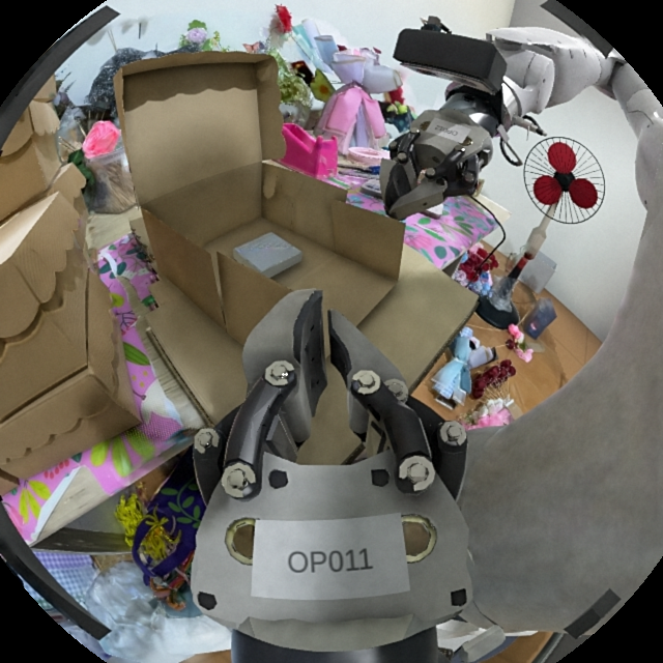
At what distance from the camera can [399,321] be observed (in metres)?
0.23

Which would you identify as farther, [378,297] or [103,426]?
[378,297]

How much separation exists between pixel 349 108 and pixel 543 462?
0.76 m

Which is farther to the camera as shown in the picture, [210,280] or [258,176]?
[258,176]

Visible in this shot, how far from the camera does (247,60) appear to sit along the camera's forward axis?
0.529 feet

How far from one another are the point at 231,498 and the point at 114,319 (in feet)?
0.74

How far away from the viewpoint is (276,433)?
0.241 feet

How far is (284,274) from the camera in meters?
0.25

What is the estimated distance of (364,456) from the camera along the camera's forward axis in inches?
24.10

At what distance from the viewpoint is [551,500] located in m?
0.10

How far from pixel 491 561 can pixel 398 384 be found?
158mm

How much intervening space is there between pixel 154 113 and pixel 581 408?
36.4 centimetres

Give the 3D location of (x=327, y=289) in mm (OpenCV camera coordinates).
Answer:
(-3, -36, 236)

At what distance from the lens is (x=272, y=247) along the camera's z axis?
24.8 cm

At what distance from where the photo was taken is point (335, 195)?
9.17 inches

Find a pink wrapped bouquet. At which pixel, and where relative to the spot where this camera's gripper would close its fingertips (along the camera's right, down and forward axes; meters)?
(341,110), offset (0.026, -0.537, 0.398)

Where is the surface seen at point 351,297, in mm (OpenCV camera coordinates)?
(17, -28, 230)
